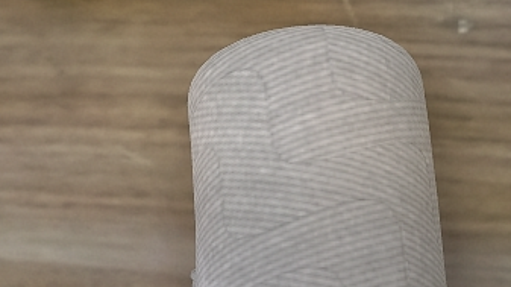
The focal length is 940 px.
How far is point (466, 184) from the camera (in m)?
0.221
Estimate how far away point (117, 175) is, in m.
0.222
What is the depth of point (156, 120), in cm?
22.6
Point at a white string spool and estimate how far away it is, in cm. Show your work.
Location: (346, 107)
Edge pixels: (195, 264), (442, 252)
Size in pixels = sqrt((442 - 195)^2 + (264 - 252)^2) = 247 px
True size: about 4.7 cm
Distance from the camera = focal length * true size / size in pixels = 940 * 4.7 / 247 = 17.9 cm
